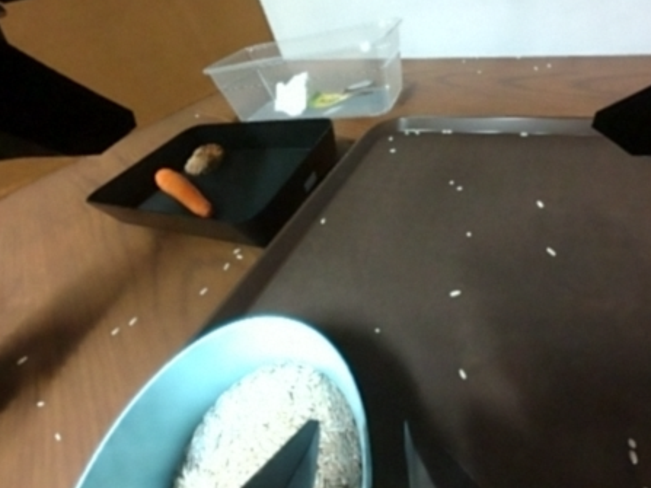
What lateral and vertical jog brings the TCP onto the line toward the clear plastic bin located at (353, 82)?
left by 1.6 centimeters, up by 28.8 centimeters
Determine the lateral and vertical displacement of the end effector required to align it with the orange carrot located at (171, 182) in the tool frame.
left by 23.9 centimeters, up by 13.6 centimeters
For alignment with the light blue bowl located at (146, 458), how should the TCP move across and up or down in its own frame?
left by 10.3 centimeters, down by 3.5 centimeters
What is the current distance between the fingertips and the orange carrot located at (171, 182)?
35.2 centimeters
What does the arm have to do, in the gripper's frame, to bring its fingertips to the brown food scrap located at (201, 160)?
left by 22.8 centimeters, up by 17.5 centimeters, forward by 25.8 centimeters
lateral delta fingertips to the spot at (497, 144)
right by 14.4 centimeters
